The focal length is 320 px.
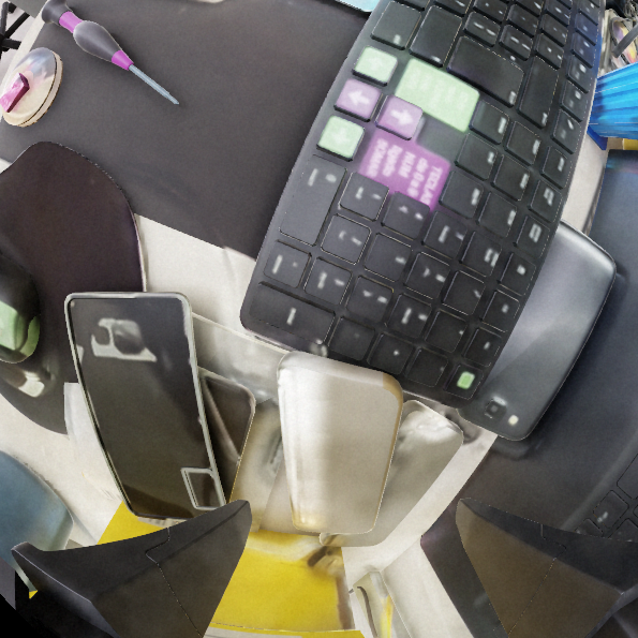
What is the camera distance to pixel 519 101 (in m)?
0.101

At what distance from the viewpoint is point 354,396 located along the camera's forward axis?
13.4 centimetres

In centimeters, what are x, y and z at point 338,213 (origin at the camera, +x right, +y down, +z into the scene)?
(0.8, -4.3, 12.4)

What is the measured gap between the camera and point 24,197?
114 mm

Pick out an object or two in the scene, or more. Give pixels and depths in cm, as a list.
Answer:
- black phone back cover (158, 450): 14.6 cm
- black keyboard (415, 136): 11.3 cm
- blue pen cup (634, 115): 8.6 cm

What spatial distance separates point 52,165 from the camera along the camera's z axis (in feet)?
0.366

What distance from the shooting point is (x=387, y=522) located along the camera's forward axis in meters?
0.213

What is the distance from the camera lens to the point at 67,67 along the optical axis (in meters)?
0.094

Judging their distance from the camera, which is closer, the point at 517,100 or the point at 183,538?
the point at 183,538

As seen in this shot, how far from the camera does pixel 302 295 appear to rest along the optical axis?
0.136m

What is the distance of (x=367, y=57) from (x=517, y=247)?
108 mm

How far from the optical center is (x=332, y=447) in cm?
15.1

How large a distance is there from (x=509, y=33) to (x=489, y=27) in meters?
0.012

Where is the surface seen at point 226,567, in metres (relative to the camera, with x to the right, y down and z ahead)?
(-0.030, 0.076, 0.074)

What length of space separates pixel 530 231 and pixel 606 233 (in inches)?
3.66

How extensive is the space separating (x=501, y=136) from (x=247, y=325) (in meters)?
0.143

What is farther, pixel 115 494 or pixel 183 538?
pixel 115 494

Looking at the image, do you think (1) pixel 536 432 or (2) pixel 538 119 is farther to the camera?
(1) pixel 536 432
